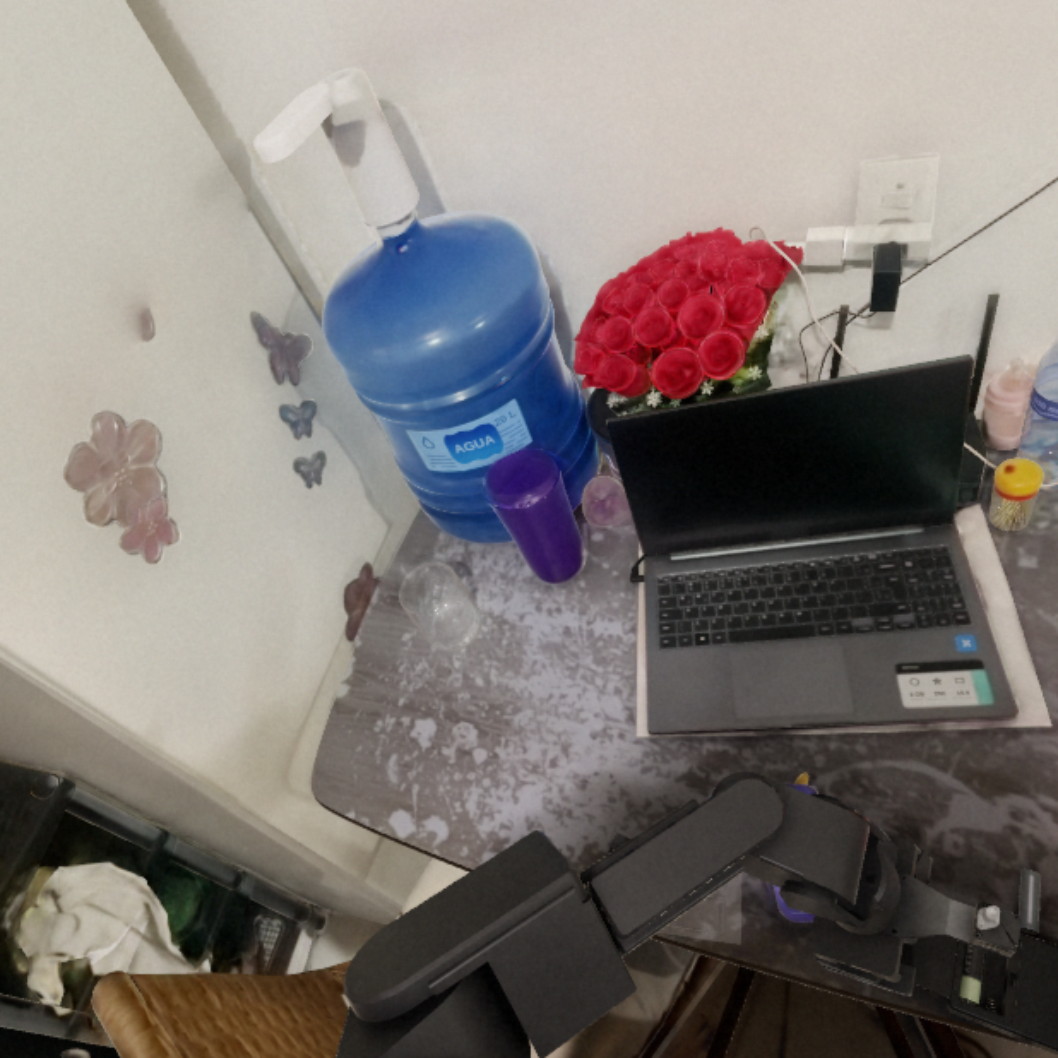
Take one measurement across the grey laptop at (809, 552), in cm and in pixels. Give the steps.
True size: about 35.5 cm
Edges: (789, 386), (832, 728)
Size in the image = sqrt((832 - 789)^2 + (728 - 386)^2) = 345 px
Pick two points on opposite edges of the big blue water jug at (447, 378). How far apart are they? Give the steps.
True size: about 24.9 cm
Edges: (364, 406), (557, 343)
Size in the image = sqrt((557 - 364)^2 + (406 - 343)^2) = 203 px
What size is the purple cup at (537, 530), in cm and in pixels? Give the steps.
True size: about 18.6 cm
Edges: (512, 451), (554, 583)
Size in the image = sqrt((554 - 512)^2 + (583 - 451)^2) = 139 px
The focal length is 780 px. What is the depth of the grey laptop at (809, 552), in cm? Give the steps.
Distance = focal length * true size / size in the image = 780 * 35.5 / 345 = 80.3 cm
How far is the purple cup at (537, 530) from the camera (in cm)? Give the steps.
Distance = focal length * true size / size in the image = 780 * 18.6 / 139 = 104.4 cm
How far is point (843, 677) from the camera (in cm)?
82.1
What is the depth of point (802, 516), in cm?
91.5
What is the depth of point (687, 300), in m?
0.785
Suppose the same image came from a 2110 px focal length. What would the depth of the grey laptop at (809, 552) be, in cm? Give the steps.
Distance = focal length * true size / size in the image = 2110 * 35.5 / 345 = 217.1 cm
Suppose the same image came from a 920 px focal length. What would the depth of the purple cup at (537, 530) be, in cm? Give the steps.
Distance = focal length * true size / size in the image = 920 * 18.6 / 139 = 123.1 cm
